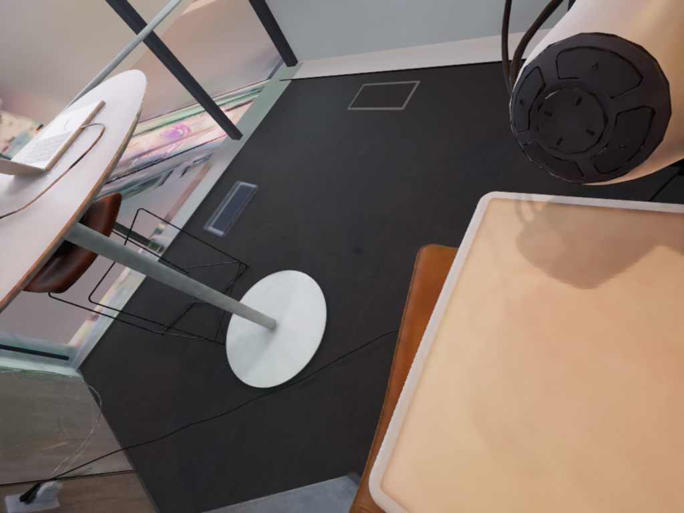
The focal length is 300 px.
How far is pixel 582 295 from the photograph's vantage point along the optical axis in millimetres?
275

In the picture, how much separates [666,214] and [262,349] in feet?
4.773

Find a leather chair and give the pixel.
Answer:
[72,266]

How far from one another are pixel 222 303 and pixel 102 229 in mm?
555

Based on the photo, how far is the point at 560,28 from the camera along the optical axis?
0.429ft

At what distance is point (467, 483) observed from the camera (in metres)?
0.248

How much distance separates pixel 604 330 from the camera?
25.6cm

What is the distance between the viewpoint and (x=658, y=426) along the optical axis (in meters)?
0.216

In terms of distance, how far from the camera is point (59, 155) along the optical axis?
0.671 m

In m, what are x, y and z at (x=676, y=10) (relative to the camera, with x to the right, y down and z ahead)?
(0.117, -0.086, 0.105)

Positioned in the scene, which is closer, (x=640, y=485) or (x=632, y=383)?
(x=640, y=485)

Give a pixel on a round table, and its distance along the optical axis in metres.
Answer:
(289, 327), 1.454 metres

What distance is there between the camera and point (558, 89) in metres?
0.138

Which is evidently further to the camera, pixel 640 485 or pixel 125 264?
pixel 125 264

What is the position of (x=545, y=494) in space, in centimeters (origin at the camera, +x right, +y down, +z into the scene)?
(15.3, 17.9, 22.5)

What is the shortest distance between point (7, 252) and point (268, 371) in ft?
3.436

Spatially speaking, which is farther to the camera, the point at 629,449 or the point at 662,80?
the point at 629,449

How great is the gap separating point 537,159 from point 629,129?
0.155 ft

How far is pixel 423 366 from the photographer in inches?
12.19
